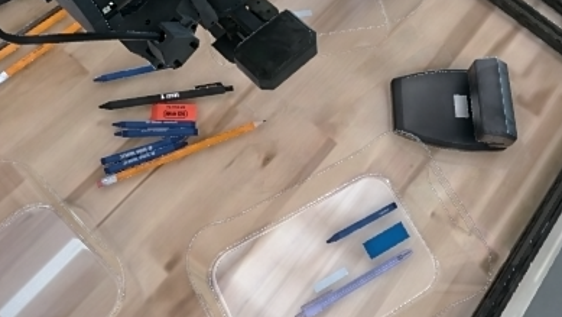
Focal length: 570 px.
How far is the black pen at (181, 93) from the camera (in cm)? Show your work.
Physical size ≈ 14.6 cm
Edge pixels: (98, 105), (232, 86)
Size in pixels = √((232 − 98)² + (105 − 86)²) = 135 px
Depth = focal length × physical size / size in pixels = 570 × 14.6 / 135 = 61.6 cm
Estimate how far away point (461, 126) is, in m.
0.67
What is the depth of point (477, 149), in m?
0.67
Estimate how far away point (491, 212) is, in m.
0.66
